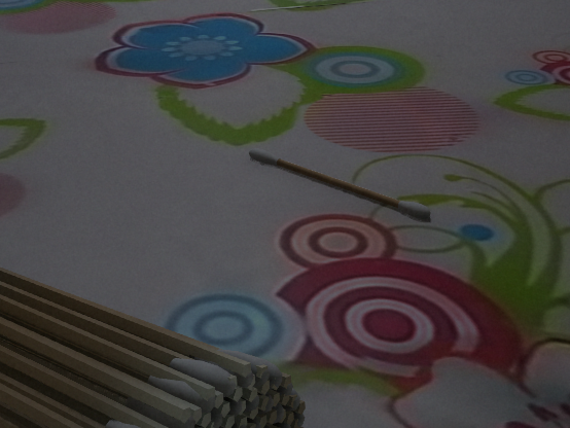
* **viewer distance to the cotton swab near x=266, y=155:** 292 mm.
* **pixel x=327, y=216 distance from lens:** 261 mm.
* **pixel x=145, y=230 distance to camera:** 254 mm.
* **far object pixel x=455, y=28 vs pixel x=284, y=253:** Pixel x=455, y=28.
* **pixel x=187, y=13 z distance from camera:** 447 mm.
